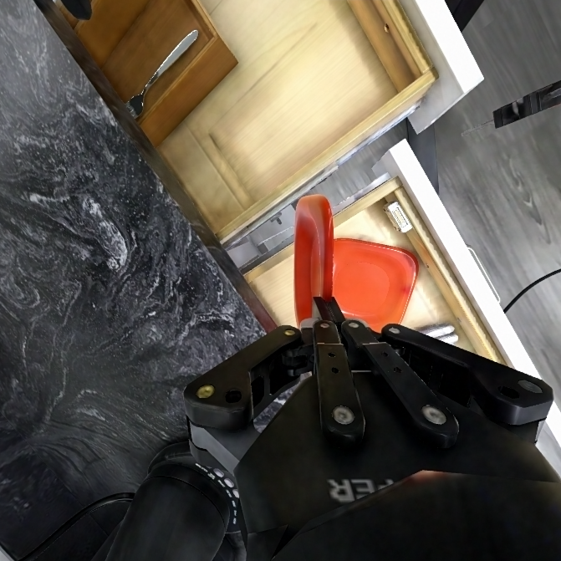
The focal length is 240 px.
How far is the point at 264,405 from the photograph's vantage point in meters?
0.108

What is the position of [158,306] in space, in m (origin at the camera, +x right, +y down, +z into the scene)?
(-0.166, 0.034, 0.335)

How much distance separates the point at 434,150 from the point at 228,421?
3.493 ft

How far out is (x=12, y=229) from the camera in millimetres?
354

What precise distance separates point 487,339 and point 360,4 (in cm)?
44.8

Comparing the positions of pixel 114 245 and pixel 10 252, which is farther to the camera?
pixel 10 252

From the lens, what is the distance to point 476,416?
0.250 ft

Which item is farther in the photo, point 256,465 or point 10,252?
point 10,252

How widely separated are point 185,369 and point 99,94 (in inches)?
13.85

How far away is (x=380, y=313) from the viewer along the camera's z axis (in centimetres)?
42.0

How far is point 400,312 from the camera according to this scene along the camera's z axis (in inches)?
15.97

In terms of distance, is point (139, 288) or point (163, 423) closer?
point (139, 288)

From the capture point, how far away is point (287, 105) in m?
0.358

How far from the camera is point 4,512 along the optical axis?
18.16 inches

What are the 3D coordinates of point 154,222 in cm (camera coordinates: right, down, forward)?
(-15.4, -7.2, 29.7)

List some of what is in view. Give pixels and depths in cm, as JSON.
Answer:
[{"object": "drawer", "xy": [401, 195], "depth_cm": 29.1}, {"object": "red plate", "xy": [315, 283], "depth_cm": 24.8}, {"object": "fork", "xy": [183, 45], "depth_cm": 35.1}]

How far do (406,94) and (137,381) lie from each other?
1.734 feet

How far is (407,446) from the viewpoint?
6.7 centimetres
